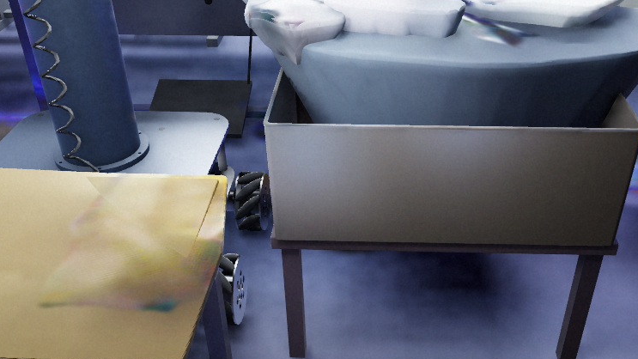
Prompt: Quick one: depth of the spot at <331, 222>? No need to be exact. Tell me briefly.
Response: The camera sees the spot at <331, 222> at a depth of 43 in.

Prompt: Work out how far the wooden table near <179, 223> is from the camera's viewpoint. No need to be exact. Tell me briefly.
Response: The range from the camera to the wooden table near <179, 223> is 35 in.

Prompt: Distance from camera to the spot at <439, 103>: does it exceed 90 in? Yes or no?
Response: no

